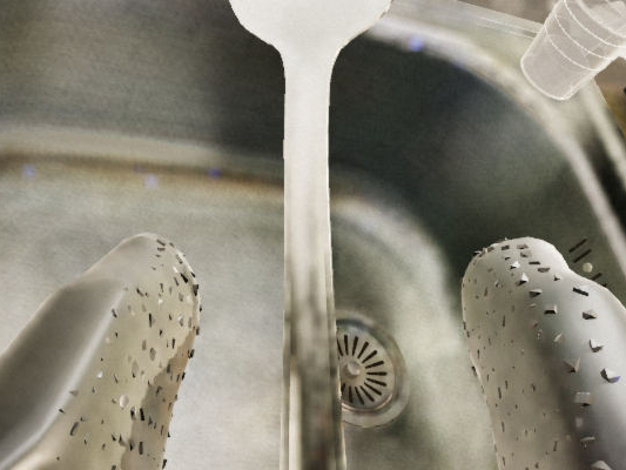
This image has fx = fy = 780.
> Depth estimate for the clear plastic cup at x=566, y=61, please. Report lengths in cm. Answer in JSON.
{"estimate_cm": 58.2}
> distance camera the surface at x=142, y=363
Report lengths in cm. Answer in JSON.
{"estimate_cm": 8.3}
> Give the depth of the surface at x=165, y=165 relative to the camera. Report lengths in cm. Answer in JSON.
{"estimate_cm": 63.3}
> What's the camera depth reading for the surface at x=468, y=11, in cm? Answer in JSON.
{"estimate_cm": 62.1}
> What is the distance between the camera and the surface at x=71, y=322, in cm? Answer in JSON.
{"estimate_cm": 7.6}
> Taking 100 cm as the threshold, is the surface at x=457, y=430 beyond it from the camera? Answer in JSON.
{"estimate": false}
